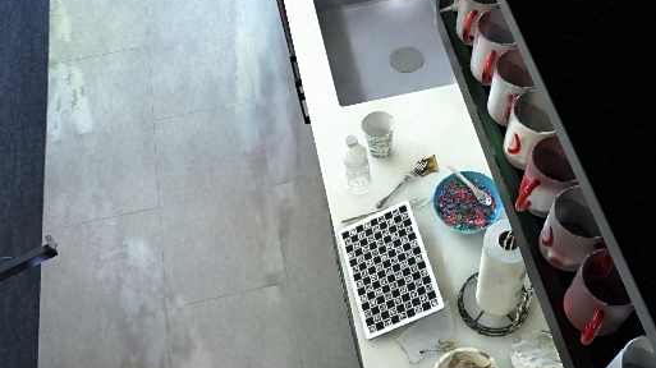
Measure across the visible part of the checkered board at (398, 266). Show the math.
Real size ≈ 20.3 cm
Endpoints: (350, 283), (428, 256)
Apparent size = √((428 - 350)² + (283 - 256)²) = 83 px
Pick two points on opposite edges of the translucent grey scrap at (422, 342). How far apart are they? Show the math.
Real size ≈ 13.1 cm
Endpoints: (406, 354), (452, 322)
Apparent size = √((452 - 406)² + (354 - 322)²) = 56 px
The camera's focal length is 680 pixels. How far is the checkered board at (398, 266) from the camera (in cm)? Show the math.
Distance = focal length · real size / apparent size = 680 · 20.3 / 83 = 166.3 cm
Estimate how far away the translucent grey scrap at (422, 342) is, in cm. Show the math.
Distance = focal length · real size / apparent size = 680 · 13.1 / 56 = 159.1 cm
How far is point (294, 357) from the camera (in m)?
2.46
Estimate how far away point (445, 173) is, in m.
1.81
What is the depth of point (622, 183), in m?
0.68
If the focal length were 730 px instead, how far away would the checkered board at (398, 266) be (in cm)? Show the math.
Distance = focal length · real size / apparent size = 730 · 20.3 / 83 = 178.5 cm
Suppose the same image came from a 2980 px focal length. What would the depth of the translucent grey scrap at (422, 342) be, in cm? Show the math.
Distance = focal length · real size / apparent size = 2980 · 13.1 / 56 = 697.1 cm
